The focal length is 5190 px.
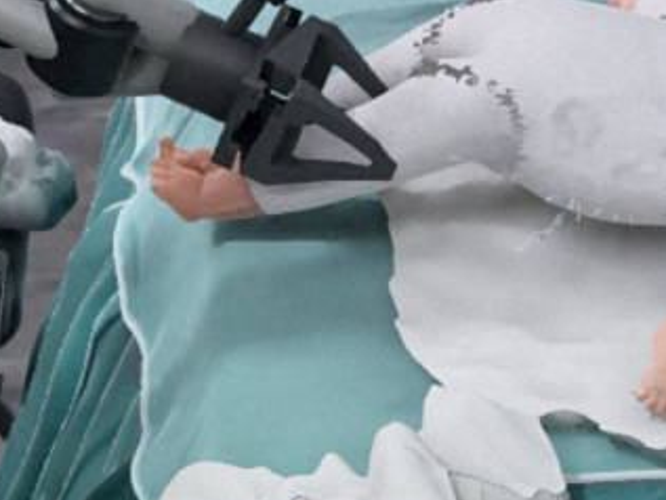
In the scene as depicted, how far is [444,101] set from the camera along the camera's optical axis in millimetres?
3018

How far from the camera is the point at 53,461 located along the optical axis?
3417mm

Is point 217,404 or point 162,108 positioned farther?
point 162,108

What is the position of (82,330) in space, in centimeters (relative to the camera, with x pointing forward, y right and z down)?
(344.2, -16.6, 5.4)

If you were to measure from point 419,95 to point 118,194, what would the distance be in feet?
1.862

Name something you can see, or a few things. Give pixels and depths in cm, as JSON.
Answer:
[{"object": "baby doll", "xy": [620, 95], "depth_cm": 300.8}]

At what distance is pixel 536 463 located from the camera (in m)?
2.833

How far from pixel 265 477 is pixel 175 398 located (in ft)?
0.715

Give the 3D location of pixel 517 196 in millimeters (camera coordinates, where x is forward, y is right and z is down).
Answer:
(3140, 112, -32)

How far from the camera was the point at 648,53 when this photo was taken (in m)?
3.048

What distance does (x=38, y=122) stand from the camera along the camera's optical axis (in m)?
4.703

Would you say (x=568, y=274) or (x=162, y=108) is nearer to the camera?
(x=568, y=274)

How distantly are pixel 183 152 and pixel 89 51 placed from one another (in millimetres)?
161

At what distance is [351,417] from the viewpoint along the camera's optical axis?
294.6cm

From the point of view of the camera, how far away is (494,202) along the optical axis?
3.135 m

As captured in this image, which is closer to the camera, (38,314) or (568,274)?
(568,274)

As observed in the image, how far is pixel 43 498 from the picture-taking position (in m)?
3.425

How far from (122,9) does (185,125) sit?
12.80 inches
